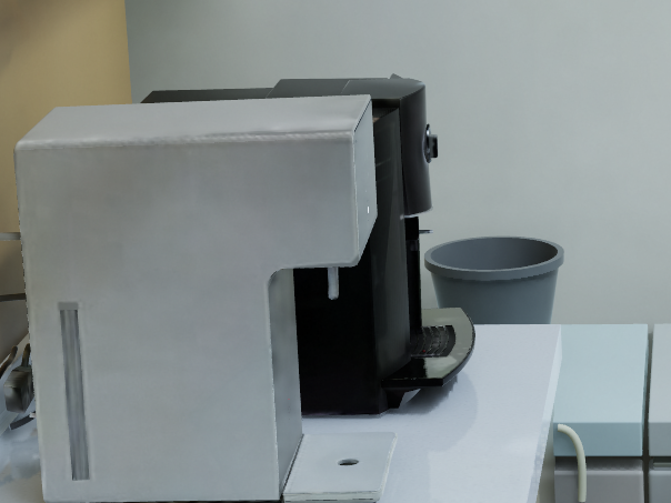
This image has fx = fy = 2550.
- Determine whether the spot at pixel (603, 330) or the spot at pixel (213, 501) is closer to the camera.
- the spot at pixel (213, 501)
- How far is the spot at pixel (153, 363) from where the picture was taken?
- 251 cm
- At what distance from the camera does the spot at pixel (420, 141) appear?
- 285 cm
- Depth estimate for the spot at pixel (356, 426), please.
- 279 cm
